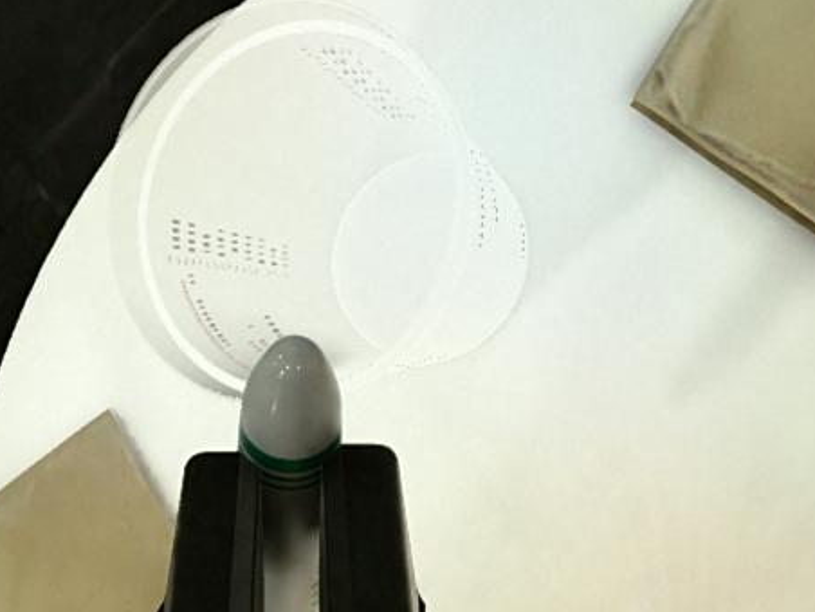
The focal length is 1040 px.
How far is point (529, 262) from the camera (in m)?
0.33
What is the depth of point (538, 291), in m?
0.33
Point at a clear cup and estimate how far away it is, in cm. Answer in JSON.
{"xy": [357, 203], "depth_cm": 34.8}
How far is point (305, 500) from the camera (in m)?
0.10
